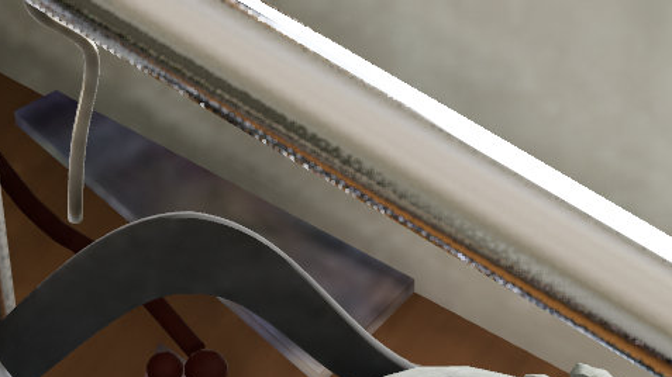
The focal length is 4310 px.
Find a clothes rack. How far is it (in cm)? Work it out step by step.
Position in the image: (241, 64)
Edges: (431, 241), (494, 135)
Apparent size = sqrt((494 - 431)^2 + (241 - 135)^2) = 123 px
Actual size ≈ 2.2 cm
Distance = focal length * actual size / apparent size = 4310 * 2.2 / 123 = 77.1 cm
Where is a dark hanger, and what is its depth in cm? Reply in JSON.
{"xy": [164, 265], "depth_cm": 86.9}
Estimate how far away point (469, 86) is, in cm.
256.7
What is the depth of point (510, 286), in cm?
75.9
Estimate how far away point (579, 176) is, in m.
2.57
